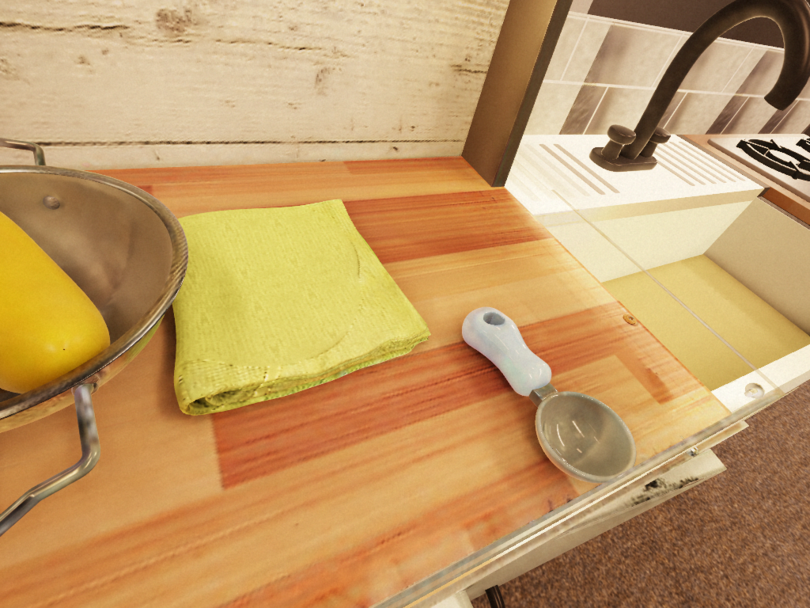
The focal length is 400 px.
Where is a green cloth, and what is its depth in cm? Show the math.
Location: (316, 317)
Opposite edges: (174, 321), (385, 268)
Size in pixels = sqrt((385 - 174)^2 + (321 - 268)^2) = 218 px
Real size ≈ 9.2 cm
Distance from the camera = focal length * real size / size in pixels = 400 * 9.2 / 218 = 16.9 cm
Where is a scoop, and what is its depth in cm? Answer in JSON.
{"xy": [592, 438], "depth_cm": 15.9}
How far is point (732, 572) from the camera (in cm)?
66.5
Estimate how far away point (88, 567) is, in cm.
10.7
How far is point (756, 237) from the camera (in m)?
0.431
